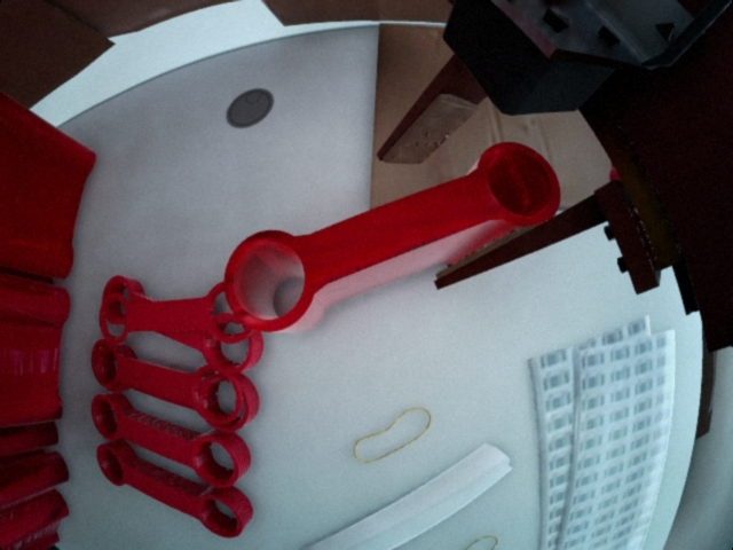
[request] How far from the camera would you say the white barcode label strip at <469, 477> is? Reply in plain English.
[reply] Looks like 169 mm.
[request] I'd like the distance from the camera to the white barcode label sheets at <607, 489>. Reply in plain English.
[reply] Approximately 156 mm.
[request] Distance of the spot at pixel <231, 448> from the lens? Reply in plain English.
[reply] 168 mm from the camera.
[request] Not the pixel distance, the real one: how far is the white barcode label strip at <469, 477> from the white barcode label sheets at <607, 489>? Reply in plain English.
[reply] Around 132 mm.
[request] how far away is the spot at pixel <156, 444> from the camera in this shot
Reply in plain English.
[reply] Close to 169 mm.
